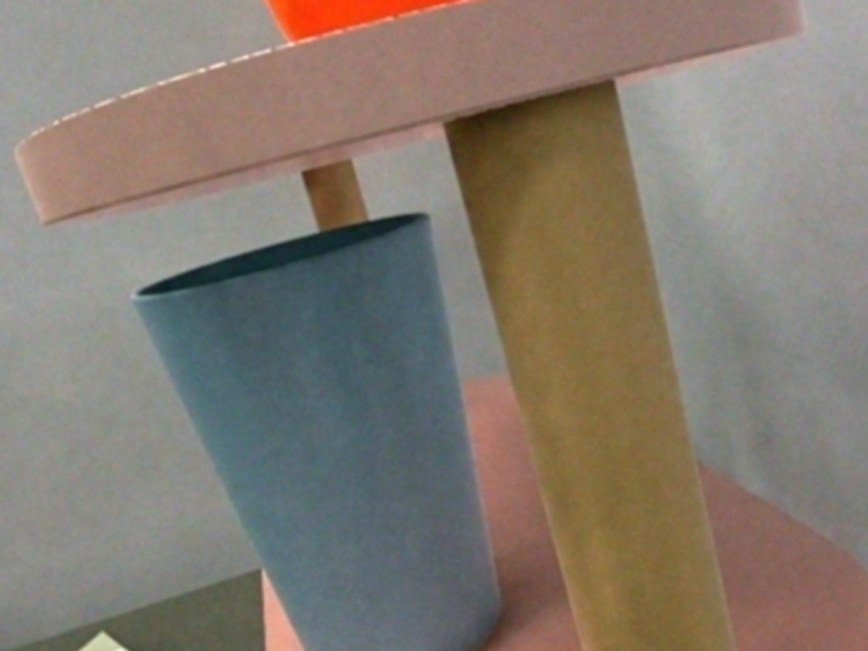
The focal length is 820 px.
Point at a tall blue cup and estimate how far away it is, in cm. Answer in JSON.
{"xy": [276, 370], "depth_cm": 20.5}
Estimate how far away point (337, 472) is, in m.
0.215
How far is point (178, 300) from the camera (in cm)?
20.1
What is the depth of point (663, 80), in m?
0.573
